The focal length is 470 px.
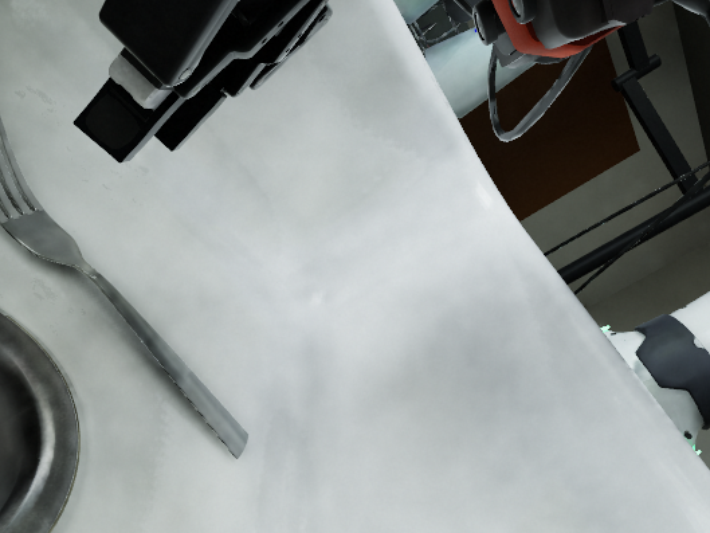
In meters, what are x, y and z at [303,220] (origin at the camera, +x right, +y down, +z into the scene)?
(-0.041, -0.039, 0.406)

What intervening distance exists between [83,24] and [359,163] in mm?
199

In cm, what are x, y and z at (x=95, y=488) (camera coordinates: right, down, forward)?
(-9.9, 8.6, 19.5)

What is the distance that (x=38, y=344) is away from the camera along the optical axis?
209mm

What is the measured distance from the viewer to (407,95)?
36.9cm

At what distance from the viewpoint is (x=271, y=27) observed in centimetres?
17.5

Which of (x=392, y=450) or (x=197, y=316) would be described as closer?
(x=392, y=450)

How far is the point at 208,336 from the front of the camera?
30.1 cm

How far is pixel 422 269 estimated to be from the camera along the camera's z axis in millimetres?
385

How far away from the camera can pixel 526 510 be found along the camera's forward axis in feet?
0.67

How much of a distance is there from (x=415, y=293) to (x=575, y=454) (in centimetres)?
17.9

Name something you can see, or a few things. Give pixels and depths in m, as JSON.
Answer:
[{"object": "fork", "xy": [46, 232], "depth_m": 0.238}]

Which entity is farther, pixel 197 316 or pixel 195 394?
pixel 197 316

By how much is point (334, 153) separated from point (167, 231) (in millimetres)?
140

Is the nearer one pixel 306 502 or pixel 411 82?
pixel 306 502

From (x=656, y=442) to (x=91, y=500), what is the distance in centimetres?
23.3

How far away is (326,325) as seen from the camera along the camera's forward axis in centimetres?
39.2

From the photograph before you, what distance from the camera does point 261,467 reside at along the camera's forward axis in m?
0.27
